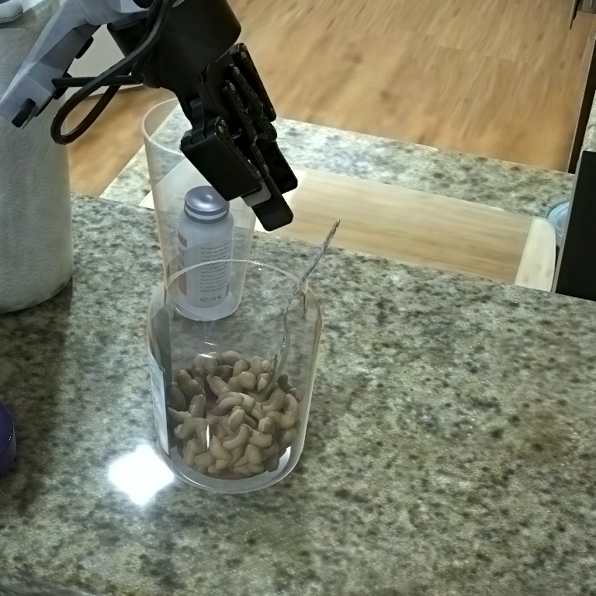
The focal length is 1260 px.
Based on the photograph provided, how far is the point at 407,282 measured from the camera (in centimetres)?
121.6

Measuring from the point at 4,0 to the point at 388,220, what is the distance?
2.742 ft

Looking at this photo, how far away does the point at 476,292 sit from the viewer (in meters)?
1.209

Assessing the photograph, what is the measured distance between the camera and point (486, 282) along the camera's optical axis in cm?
122.2

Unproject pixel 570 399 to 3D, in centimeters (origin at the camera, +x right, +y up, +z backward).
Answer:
(23.6, -8.8, -108.6)

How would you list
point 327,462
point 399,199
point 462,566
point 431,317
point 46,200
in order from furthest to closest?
1. point 399,199
2. point 431,317
3. point 46,200
4. point 327,462
5. point 462,566

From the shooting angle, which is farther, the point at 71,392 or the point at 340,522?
the point at 71,392

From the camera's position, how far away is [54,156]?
3.567ft

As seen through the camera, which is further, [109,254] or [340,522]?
[109,254]

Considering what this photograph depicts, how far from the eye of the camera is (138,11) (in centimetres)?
74.6

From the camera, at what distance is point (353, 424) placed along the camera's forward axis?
1.042 meters

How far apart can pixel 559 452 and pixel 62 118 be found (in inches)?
20.75

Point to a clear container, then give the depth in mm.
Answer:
(250, 393), 895 mm

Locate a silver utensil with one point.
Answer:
(330,233)

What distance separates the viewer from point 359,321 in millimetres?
1159

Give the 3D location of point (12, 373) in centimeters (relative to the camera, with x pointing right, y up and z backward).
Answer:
(-24.3, -6.5, -107.1)

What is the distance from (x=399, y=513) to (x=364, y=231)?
555 millimetres

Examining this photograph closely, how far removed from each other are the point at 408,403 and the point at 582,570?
0.215 metres

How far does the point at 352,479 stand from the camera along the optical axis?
38.97 inches
